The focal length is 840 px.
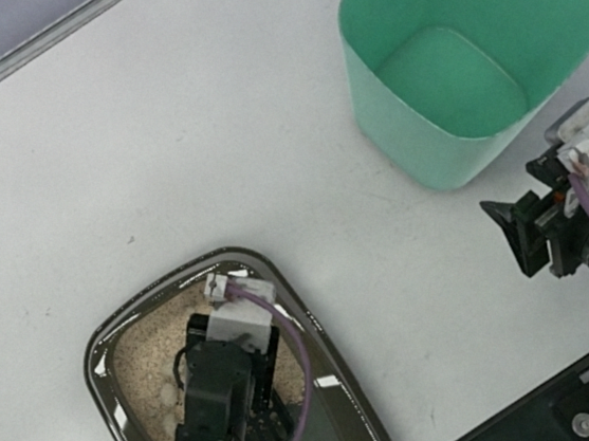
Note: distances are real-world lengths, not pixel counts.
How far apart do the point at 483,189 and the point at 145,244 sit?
0.42m

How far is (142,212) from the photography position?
105.3cm

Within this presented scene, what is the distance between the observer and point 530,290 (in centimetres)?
100.5

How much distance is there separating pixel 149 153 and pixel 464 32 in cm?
42.0

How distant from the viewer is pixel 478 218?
3.368 feet

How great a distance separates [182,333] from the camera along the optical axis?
3.257 ft

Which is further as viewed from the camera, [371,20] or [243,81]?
[243,81]

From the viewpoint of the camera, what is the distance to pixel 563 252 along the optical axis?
2.086 ft

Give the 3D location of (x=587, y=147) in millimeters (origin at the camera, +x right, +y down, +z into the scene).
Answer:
(181, -45, 538)

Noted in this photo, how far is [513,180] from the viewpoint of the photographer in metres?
1.03

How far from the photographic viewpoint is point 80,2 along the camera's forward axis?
1.12 meters

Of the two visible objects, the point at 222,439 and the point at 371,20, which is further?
the point at 371,20

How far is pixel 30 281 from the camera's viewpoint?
1043mm

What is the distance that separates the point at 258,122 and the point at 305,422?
450mm

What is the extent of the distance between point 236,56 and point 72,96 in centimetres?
22.1

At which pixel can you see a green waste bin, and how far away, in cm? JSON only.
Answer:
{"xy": [457, 89], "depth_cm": 105.9}

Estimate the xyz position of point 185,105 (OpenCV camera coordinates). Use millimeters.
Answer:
(-140, -148, 1079)
